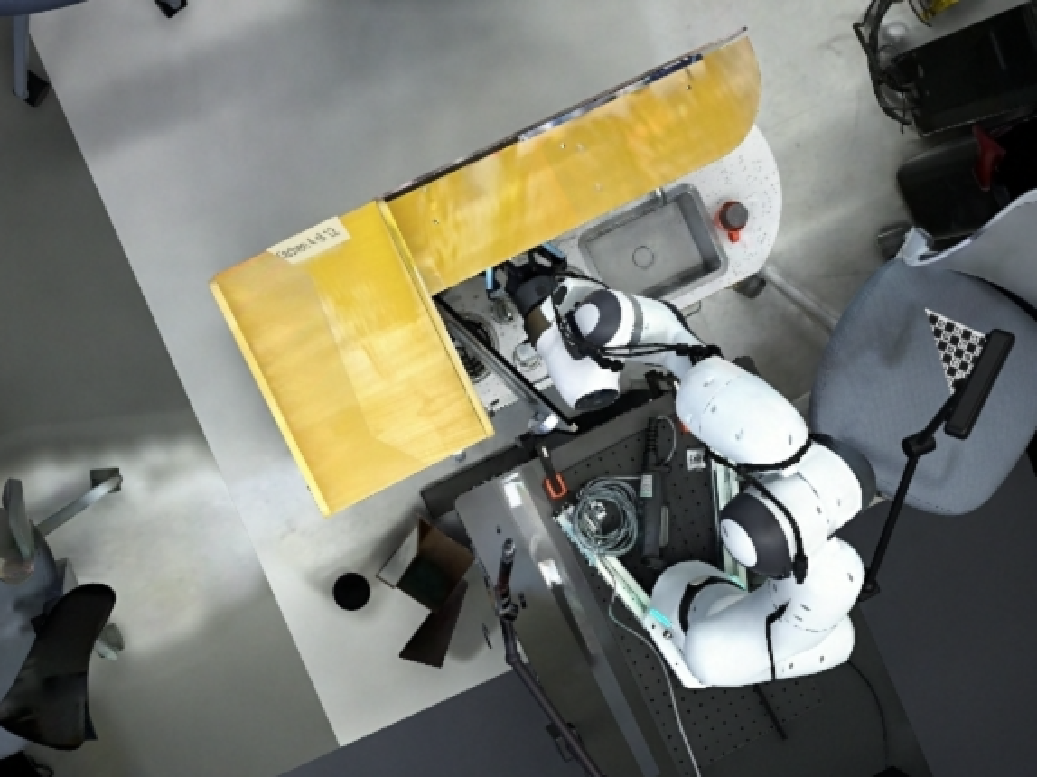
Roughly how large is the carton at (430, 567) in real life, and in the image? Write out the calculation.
True span ≈ 15.8 cm
Endpoints: (397, 545), (457, 585)
Span in pixels = sqrt((457 - 397)^2 + (585 - 545)^2) = 72 px
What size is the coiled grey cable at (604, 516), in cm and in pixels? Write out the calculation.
True span ≈ 13.0 cm
Endpoints: (604, 480), (604, 556)
Span in pixels = 556 - 480 = 76 px
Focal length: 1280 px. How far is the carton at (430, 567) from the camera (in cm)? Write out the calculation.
Depth = focal length * true span / span in pixels = 1280 * 15.8 / 72 = 280.9 cm
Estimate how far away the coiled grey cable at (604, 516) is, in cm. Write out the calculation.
Depth = focal length * true span / span in pixels = 1280 * 13.0 / 76 = 218.9 cm
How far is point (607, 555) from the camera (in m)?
2.195
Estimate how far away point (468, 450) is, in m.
2.924
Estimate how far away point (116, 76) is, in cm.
276.9
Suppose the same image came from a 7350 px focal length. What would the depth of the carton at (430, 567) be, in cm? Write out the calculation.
Depth = focal length * true span / span in pixels = 7350 * 15.8 / 72 = 1612.9 cm
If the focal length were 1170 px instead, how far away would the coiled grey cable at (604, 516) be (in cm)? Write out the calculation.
Depth = focal length * true span / span in pixels = 1170 * 13.0 / 76 = 200.1 cm
